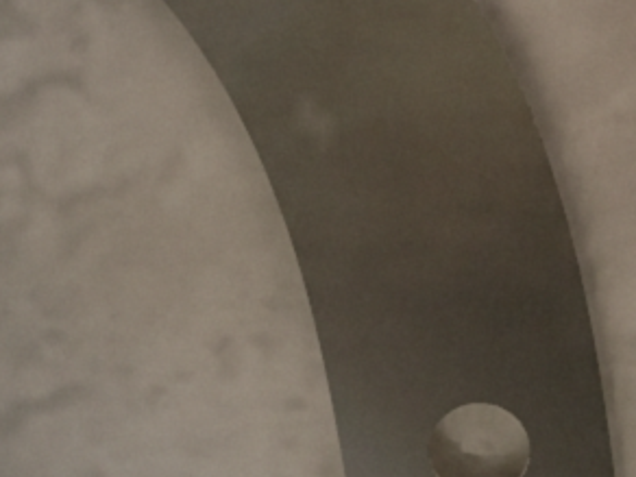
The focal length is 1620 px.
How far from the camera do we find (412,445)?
140 mm

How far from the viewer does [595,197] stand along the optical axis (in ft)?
0.45

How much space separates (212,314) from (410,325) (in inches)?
0.70

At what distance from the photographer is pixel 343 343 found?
5.46 inches

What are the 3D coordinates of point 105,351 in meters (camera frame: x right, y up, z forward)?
(-0.018, -0.010, 0.145)

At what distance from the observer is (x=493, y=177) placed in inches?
5.28

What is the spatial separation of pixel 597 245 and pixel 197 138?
0.116ft

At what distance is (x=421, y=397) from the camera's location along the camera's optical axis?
13.9cm

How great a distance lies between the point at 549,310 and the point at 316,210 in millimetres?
21

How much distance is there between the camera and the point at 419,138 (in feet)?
0.44

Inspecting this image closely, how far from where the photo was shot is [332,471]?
14.5cm

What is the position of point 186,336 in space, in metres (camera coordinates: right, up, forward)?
(-0.011, -0.009, 0.144)

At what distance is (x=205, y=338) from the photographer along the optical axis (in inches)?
5.66

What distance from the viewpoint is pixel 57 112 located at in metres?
0.14

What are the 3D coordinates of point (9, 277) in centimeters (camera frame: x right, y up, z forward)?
(-2.7, -0.3, 14.5)
